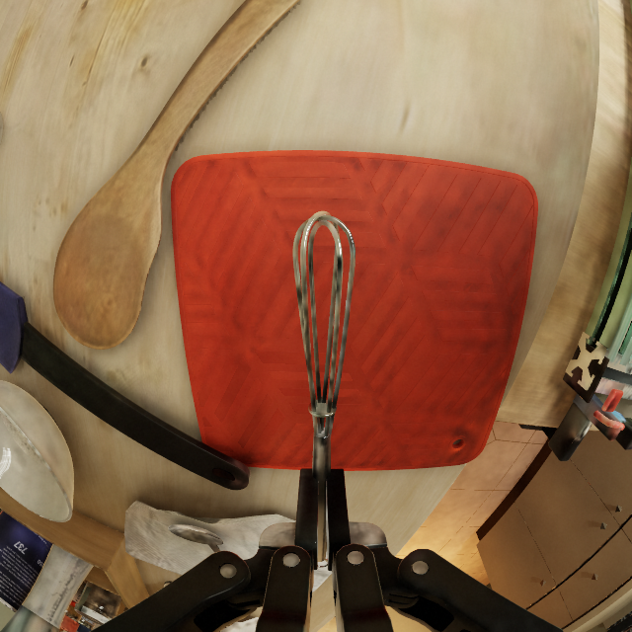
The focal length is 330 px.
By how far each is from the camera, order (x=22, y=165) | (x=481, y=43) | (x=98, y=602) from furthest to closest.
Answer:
(x=98, y=602) > (x=22, y=165) > (x=481, y=43)

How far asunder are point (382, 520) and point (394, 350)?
158mm

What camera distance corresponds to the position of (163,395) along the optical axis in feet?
0.606

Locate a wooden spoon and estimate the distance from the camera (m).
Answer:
[107, 252], 0.149 m

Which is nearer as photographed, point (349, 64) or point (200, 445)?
point (349, 64)

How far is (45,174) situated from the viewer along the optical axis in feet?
0.450

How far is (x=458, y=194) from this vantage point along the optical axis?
138 mm

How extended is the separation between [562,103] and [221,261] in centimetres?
21.0

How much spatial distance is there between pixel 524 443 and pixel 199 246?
178.5cm

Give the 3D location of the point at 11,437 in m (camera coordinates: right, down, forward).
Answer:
(-0.288, 0.115, 0.196)

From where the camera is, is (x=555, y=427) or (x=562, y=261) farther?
(x=555, y=427)

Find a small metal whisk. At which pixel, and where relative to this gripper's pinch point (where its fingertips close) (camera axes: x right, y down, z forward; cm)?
(328, 407), offset (0.2, -4.0, -2.3)

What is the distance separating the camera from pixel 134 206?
0.138 meters

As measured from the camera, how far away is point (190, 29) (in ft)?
0.371

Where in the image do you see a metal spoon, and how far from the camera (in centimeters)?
(199,534), 23.0 centimeters

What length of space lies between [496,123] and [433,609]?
0.684 ft

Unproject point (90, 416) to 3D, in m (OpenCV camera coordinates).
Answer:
(-0.169, 0.075, 0.195)

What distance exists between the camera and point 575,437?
0.736 feet

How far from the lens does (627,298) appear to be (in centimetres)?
17.3

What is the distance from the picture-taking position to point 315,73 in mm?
124
